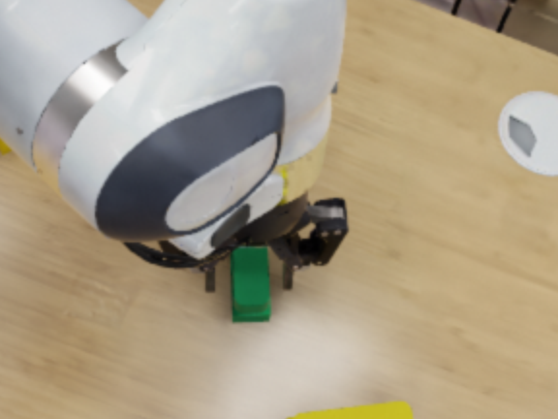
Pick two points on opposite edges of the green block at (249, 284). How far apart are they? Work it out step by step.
Real span ≈ 3.0 cm
Opposite edges: (230, 285), (269, 283)
Apparent span = √((269 - 230)² + (285 - 283)²) = 39 px
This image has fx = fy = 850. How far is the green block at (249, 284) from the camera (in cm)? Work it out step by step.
Distance from the camera = focal length · real span / apparent span = 850 · 3.0 / 39 = 65.4 cm
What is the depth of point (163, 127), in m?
0.379
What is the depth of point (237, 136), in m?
0.401
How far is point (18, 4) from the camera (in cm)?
39.9
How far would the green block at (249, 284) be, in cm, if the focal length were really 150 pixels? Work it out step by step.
Distance from the camera = focal length · real span / apparent span = 150 · 3.0 / 39 = 11.5 cm
